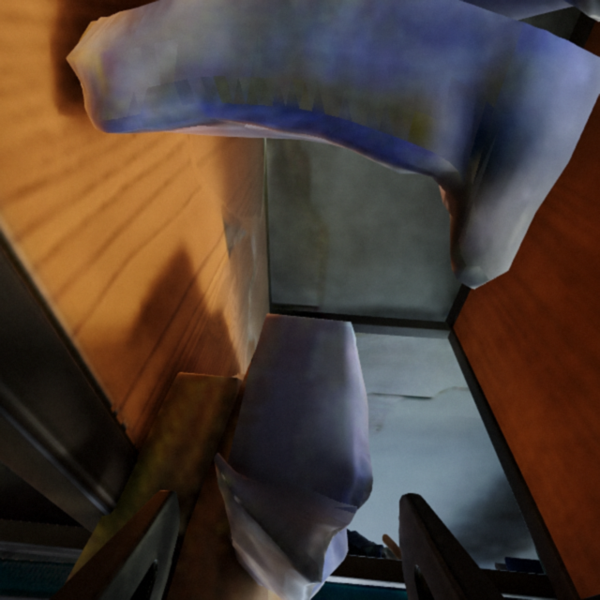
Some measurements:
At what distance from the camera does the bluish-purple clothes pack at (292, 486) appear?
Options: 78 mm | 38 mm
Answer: 78 mm
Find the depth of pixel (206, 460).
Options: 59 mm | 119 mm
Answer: 119 mm
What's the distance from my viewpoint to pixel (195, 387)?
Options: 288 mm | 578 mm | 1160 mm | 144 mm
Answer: 144 mm
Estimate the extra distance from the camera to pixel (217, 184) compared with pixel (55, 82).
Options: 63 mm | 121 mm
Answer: 121 mm
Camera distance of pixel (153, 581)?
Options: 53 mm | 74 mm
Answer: 74 mm
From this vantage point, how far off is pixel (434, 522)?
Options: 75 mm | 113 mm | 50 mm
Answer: 75 mm
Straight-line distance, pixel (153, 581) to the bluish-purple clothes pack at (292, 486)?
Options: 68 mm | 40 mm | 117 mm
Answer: 40 mm
